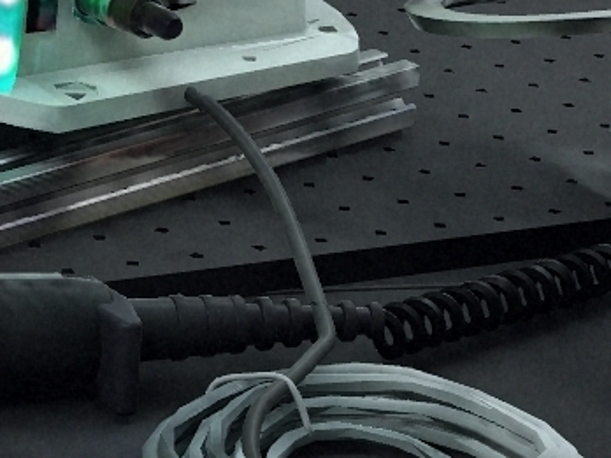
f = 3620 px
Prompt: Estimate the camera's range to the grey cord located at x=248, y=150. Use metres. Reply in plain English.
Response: The camera is 1.27m from the grey cord located at x=248, y=150.

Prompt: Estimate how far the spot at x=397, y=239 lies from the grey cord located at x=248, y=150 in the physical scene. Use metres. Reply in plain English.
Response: Somewhere around 0.07m.

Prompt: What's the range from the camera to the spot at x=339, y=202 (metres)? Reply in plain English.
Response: Its depth is about 1.33m.

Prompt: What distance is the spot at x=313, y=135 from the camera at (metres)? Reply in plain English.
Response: Looks like 1.36m.

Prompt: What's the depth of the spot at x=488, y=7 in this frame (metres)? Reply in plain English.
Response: 1.58m or so.

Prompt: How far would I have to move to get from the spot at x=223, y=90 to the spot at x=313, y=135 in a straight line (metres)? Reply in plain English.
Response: That's roughly 0.07m.

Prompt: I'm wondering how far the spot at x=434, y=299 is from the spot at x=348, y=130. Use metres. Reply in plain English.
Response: It comes to 0.17m.

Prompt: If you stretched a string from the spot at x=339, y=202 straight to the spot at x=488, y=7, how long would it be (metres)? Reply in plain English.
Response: 0.27m or so.

